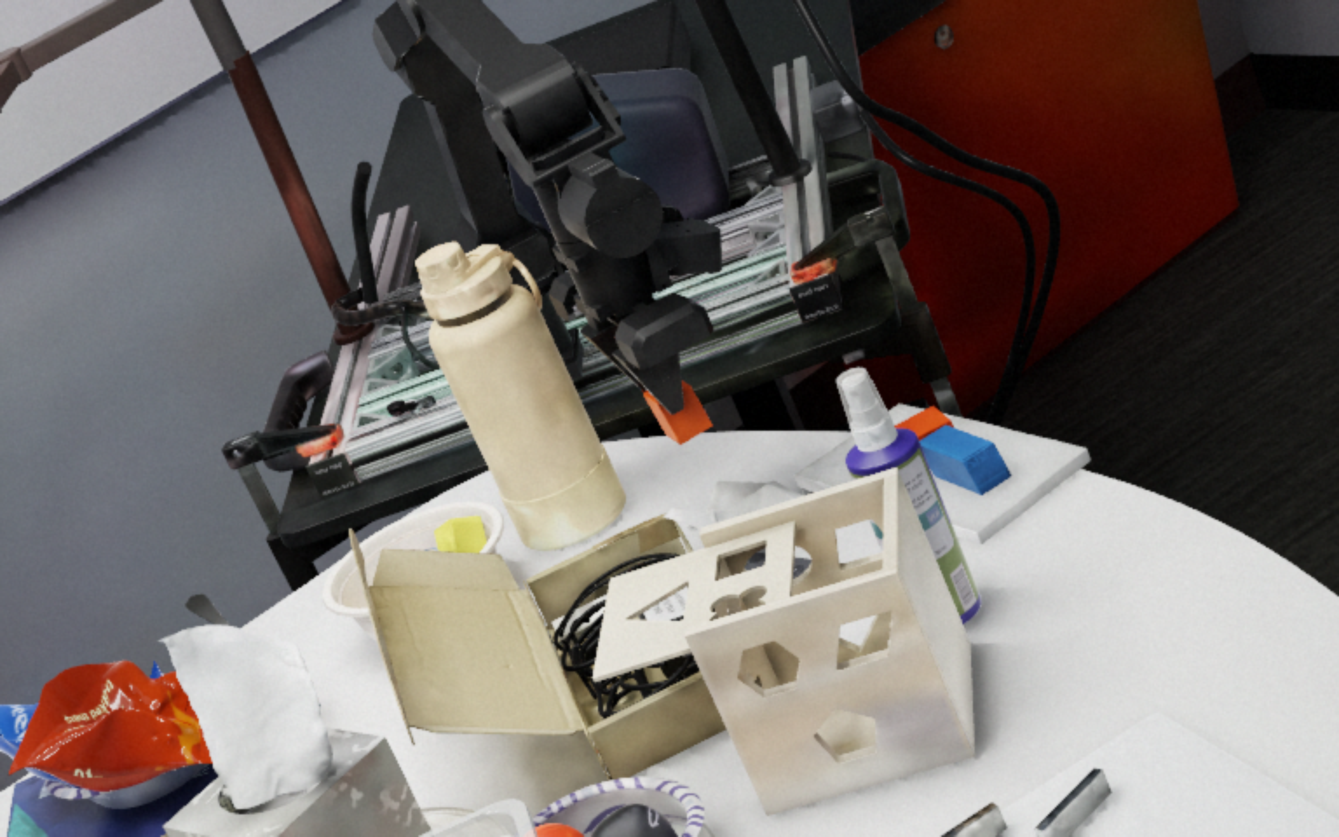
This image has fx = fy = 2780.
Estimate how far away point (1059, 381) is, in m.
3.944
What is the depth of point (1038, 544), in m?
1.954
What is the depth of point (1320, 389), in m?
3.630
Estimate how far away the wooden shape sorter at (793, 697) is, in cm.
185.3
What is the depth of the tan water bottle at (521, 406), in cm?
229.8
